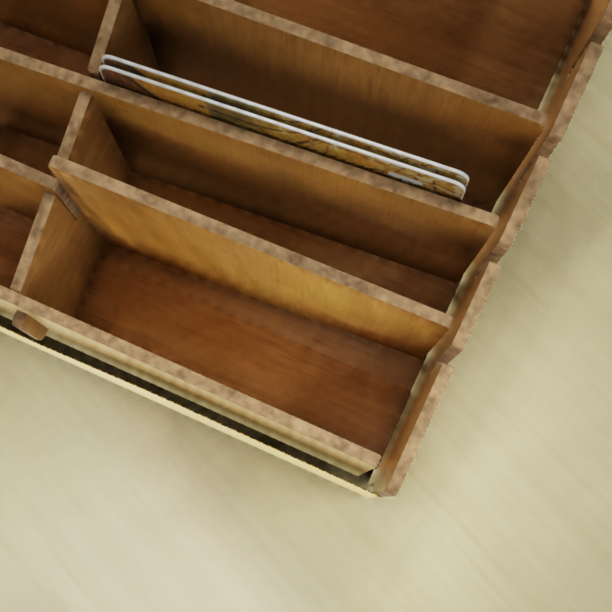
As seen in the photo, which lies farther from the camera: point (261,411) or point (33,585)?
point (33,585)
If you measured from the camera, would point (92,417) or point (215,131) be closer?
point (215,131)
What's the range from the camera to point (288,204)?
~9.0 inches
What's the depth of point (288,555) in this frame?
~10.4 inches
